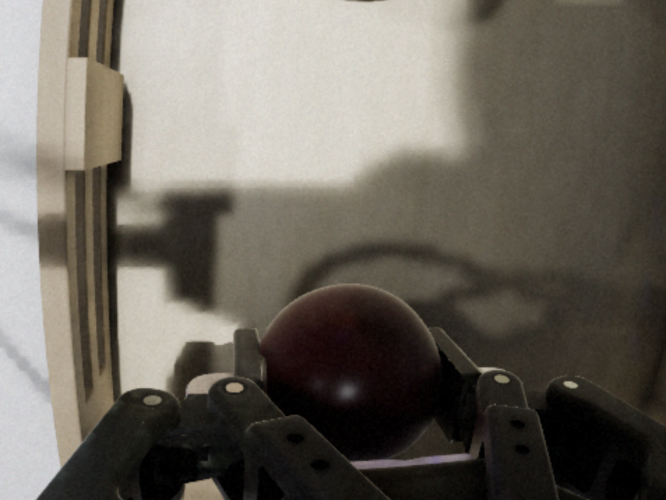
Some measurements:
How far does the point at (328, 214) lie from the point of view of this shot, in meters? Approximately 0.192 m.
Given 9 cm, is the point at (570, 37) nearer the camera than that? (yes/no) no
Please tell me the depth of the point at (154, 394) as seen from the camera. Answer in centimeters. 11.0 cm.
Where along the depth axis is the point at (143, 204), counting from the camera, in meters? About 0.179 m from the camera.
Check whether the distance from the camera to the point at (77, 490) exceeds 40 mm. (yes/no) yes
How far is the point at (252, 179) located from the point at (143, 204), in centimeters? Looks like 3.9 cm.
